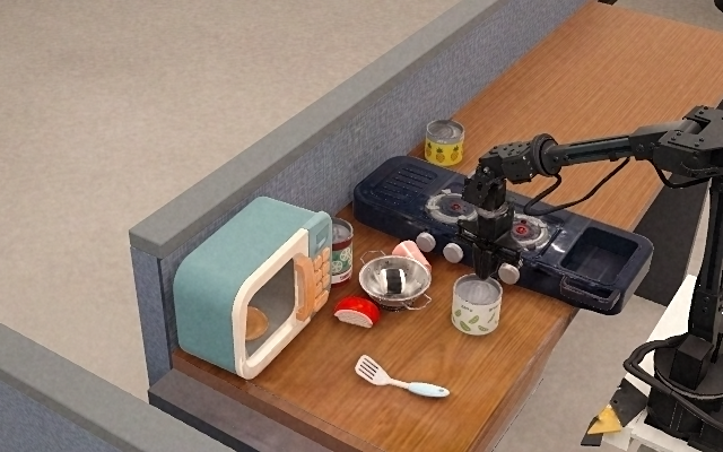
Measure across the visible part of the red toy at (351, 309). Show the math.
Real size ≈ 5.9 cm
Edges: (336, 306), (379, 316)
Size in the image = √((379 − 336)² + (316 − 306)²) = 44 px
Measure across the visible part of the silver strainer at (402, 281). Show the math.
Real size ≈ 9.8 cm
Edges: (359, 281), (431, 281)
Size in the image = 431 − 359 = 72 px
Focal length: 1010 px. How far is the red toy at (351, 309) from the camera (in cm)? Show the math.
Depth = focal length × real size ÷ size in the image = 1010 × 5.9 ÷ 44 = 135.4 cm
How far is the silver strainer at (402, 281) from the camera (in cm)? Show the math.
Depth = focal length × real size ÷ size in the image = 1010 × 9.8 ÷ 72 = 137.5 cm
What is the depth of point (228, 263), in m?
1.216
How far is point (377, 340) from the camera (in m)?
1.336
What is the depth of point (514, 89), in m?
1.921
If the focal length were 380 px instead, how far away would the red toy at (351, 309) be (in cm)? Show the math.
Depth = focal length × real size ÷ size in the image = 380 × 5.9 ÷ 44 = 51.0 cm
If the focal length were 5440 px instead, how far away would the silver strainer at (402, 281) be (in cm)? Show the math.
Depth = focal length × real size ÷ size in the image = 5440 × 9.8 ÷ 72 = 740.4 cm
